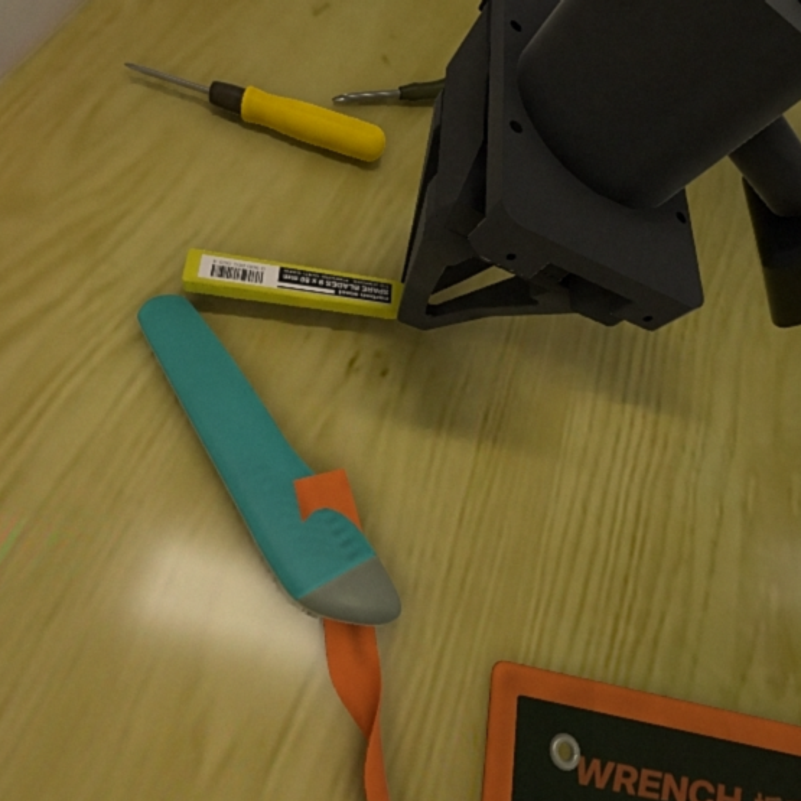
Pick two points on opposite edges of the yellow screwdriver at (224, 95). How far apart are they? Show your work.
Actual span ≈ 13.8 cm
Opposite edges: (124, 63), (383, 147)
Span in pixels = √((383 - 124)² + (147 - 63)²) = 272 px
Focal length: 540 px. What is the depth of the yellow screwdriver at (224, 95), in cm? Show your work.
Depth = focal length · actual span / span in pixels = 540 · 13.8 / 272 = 27.4 cm
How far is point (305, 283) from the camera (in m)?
0.226
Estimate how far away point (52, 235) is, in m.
0.240
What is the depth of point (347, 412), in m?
0.230
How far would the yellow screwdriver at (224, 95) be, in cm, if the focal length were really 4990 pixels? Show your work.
Depth = focal length · actual span / span in pixels = 4990 · 13.8 / 272 = 253.2 cm
